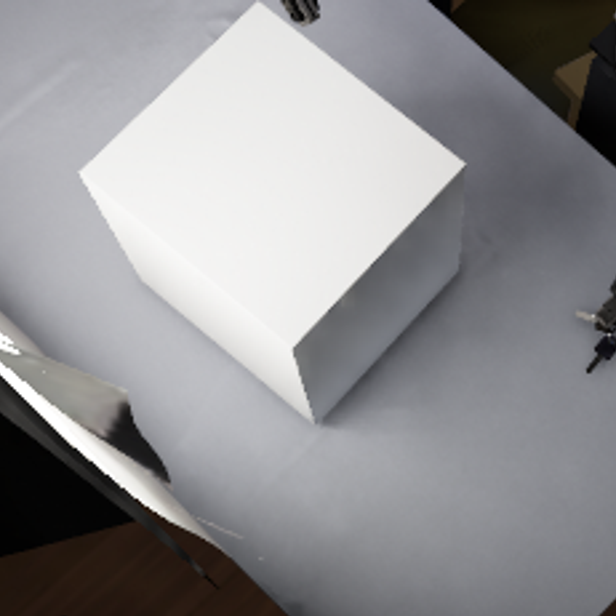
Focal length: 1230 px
> The white cabinet at <249, 188> width? I need it in millimeters. Don't use digits.
three hundred twenty-eight millimetres
